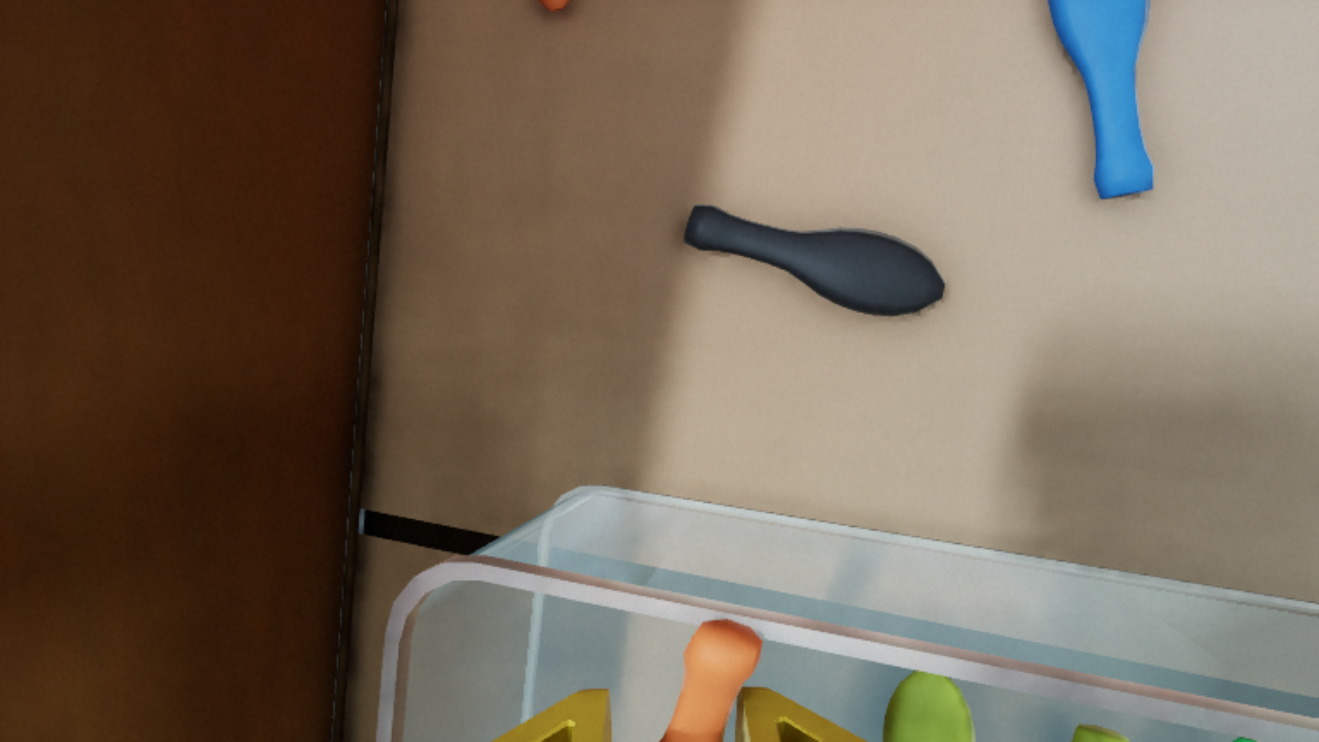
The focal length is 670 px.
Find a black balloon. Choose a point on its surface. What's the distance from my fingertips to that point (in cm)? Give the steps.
Where the fingertips would meet: pixel (674, 704), depth ≈ 9.5 cm
Black balloon: pixel (814, 256), depth ≈ 12.2 cm
Ahead = object depth - fingertip depth = 12.2 - 9.5 = 2.7 cm
Right of the fingertips ≈ 2.6 cm
Down from the fingertips ≈ -6.9 cm
Distance = √(ahead² + right² + down²) = √(2.7² + 2.6² + (-6.9)²) = 7.9 cm
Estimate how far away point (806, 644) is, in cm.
7.7
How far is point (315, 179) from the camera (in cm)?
12.8
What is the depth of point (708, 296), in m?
0.131
